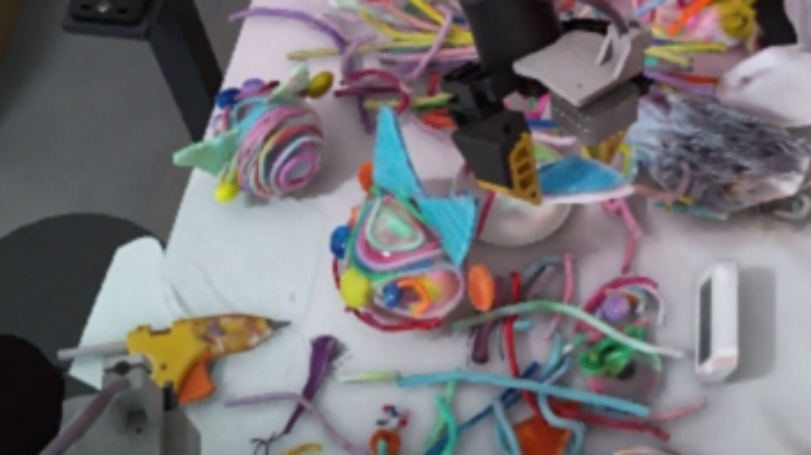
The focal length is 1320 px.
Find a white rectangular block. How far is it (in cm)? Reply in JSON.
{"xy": [719, 312], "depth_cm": 95.1}
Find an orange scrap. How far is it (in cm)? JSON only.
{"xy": [534, 444], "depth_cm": 94.8}
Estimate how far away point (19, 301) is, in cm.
138.2
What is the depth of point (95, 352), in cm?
100.7
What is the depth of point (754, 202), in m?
1.02
